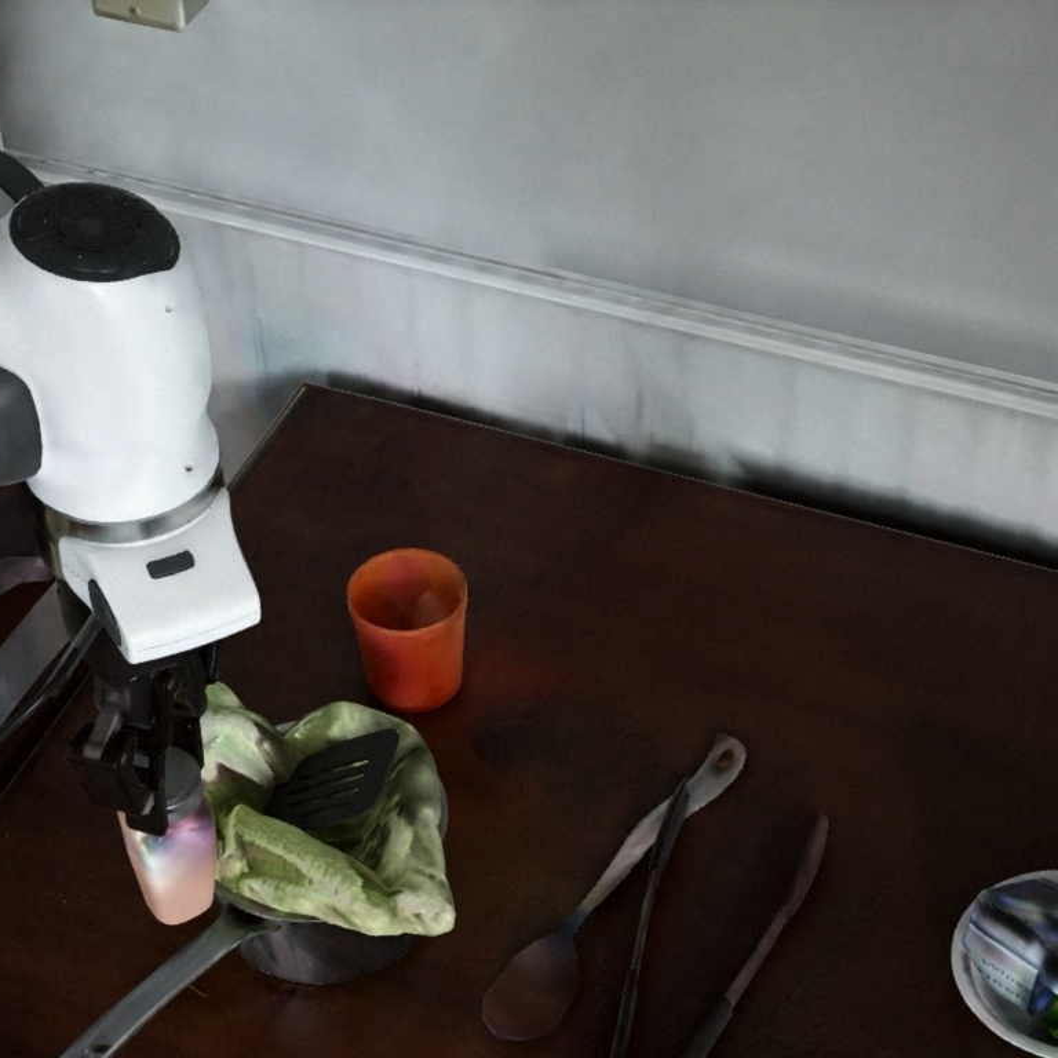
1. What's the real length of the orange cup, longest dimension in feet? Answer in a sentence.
Lengthwise, the orange cup comes in at around 0.3ft.
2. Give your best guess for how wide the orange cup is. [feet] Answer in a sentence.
The orange cup measures 0.2ft across.
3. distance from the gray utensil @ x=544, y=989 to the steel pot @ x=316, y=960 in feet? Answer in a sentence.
The 3D distance between the gray utensil @ x=544, y=989 and the steel pot @ x=316, y=960 comes to 0.4ft.
